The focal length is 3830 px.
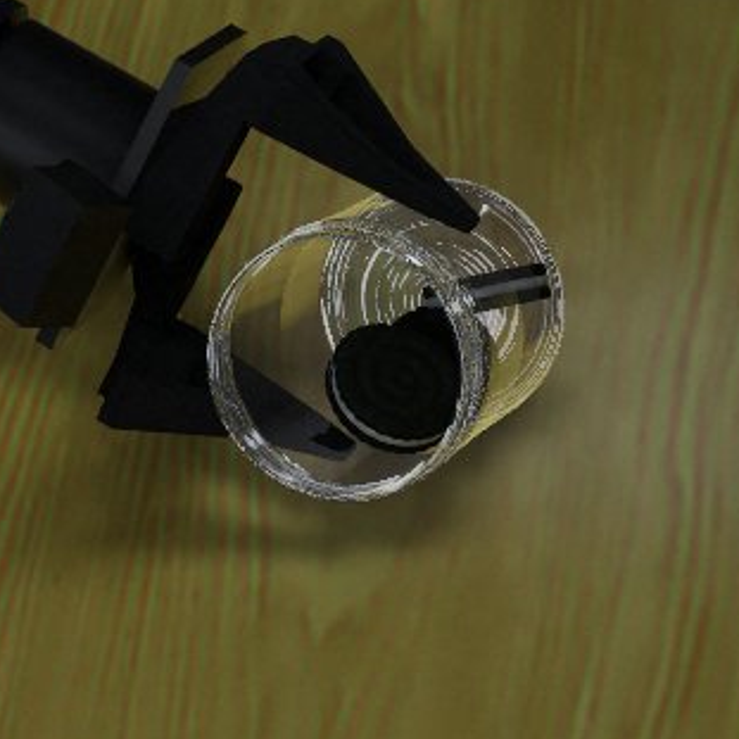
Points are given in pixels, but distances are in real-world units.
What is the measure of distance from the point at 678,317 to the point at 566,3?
0.138 metres

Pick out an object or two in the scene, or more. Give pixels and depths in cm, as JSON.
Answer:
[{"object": "black sandwich biscuit", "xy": [379, 364], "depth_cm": 121.0}, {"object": "clear jar", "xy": [352, 283], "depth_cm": 125.9}]

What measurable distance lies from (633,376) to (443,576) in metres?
0.100

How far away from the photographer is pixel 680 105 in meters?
1.355

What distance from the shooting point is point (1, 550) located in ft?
4.172

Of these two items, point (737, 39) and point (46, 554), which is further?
point (737, 39)

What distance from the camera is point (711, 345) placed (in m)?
1.303

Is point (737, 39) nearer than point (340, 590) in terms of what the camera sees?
No

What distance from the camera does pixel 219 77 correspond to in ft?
3.990

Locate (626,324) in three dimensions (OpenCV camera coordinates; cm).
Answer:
(8.8, -1.5, 130.9)

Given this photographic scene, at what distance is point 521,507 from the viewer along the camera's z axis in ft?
4.178

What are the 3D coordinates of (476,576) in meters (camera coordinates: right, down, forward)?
(0.035, 0.068, 1.261)

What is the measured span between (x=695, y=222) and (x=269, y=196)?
0.149 m

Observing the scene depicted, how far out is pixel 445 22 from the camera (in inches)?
54.19

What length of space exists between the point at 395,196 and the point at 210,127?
2.38 inches

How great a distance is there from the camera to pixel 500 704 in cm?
123.6

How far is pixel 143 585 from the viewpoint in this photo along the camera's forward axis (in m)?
1.263
